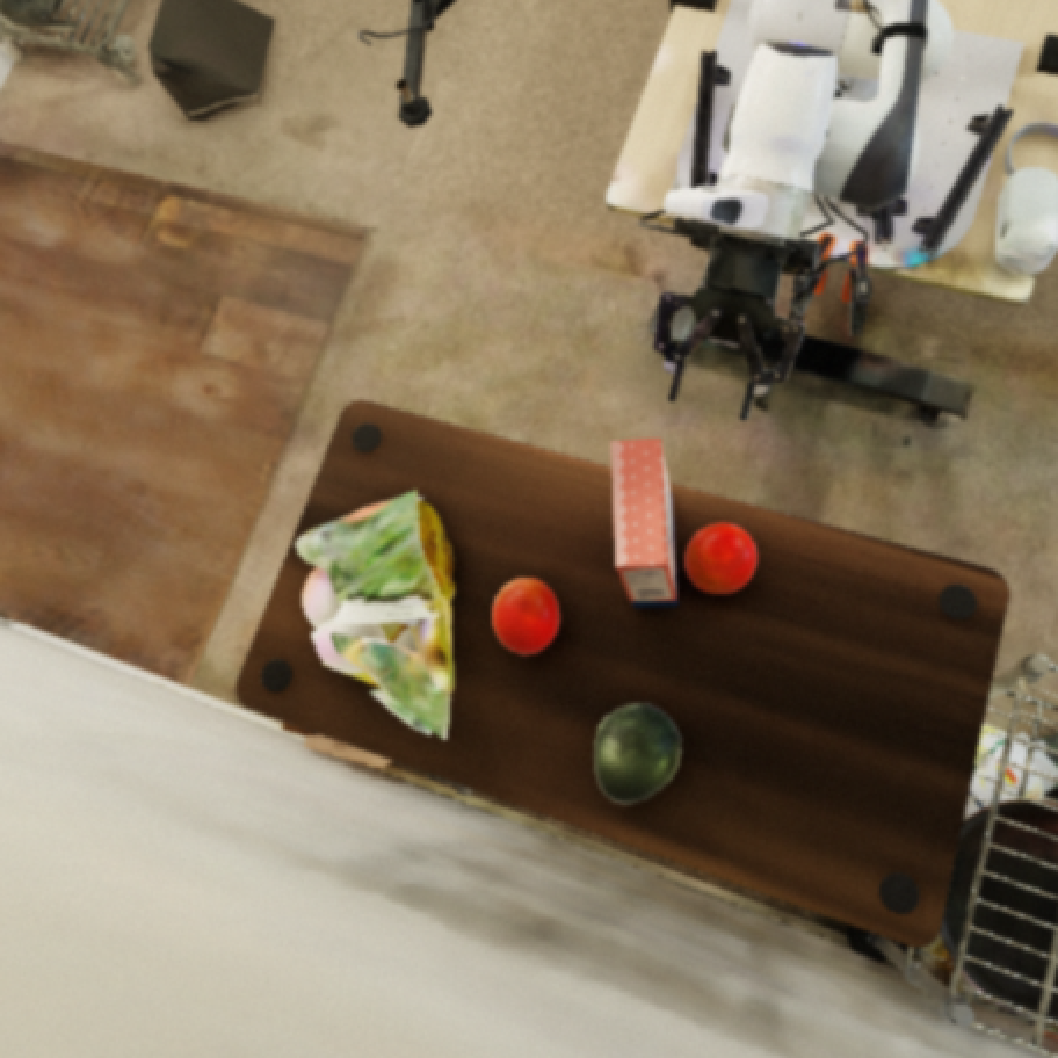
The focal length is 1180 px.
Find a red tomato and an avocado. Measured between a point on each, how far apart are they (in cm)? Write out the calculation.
Red tomato: at (725, 569), depth ≈ 94.3 cm
Avocado: at (632, 755), depth ≈ 89.5 cm
Gap across the image ≈ 15.6 cm
Depth gap = 94.3 − 89.5 = 4.8 cm
Total distance = √(gap across the image² + depth gap²) = √(15.6² + 4.8²) = 16.3 cm
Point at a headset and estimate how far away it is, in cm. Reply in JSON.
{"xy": [1022, 200], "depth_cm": 172.7}
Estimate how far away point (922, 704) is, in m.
0.928
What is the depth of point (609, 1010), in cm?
87.4
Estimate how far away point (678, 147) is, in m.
1.942
